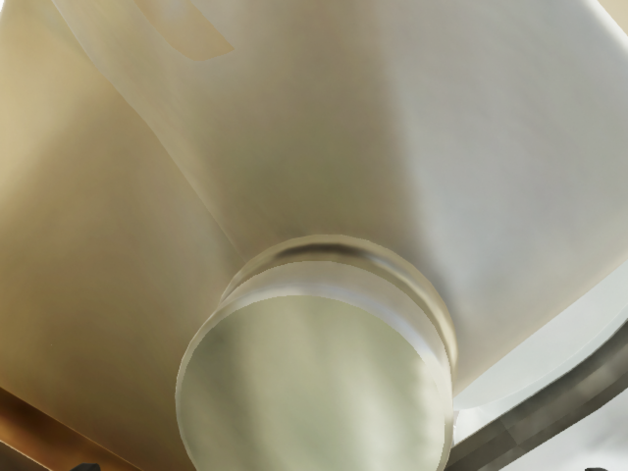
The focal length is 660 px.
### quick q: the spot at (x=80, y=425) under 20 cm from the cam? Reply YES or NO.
YES

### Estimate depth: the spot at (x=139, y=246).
approx. 14.2 cm

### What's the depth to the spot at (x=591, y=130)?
approx. 12.4 cm

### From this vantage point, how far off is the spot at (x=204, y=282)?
approx. 14.2 cm

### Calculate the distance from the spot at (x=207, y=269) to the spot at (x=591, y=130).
approx. 8.2 cm

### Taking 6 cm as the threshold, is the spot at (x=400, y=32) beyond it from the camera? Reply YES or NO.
YES

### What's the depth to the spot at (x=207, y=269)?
approx. 14.1 cm

